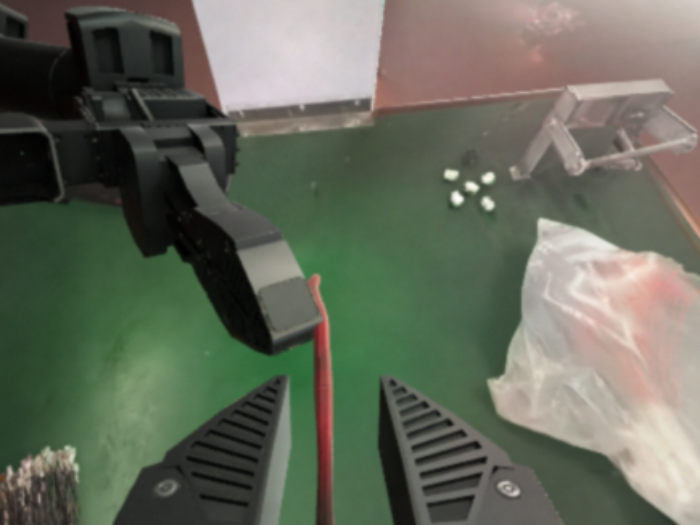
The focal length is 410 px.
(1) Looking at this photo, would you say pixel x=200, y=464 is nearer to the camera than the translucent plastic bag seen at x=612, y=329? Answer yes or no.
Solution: Yes.
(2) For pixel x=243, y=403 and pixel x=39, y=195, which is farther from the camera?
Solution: Pixel x=39, y=195.
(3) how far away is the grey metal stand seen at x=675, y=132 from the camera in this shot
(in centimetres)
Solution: 50.3 centimetres.
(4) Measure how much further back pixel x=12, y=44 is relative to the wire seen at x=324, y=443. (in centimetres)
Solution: 24.5 centimetres.
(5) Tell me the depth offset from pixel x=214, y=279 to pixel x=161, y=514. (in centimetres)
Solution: -13.7 centimetres.
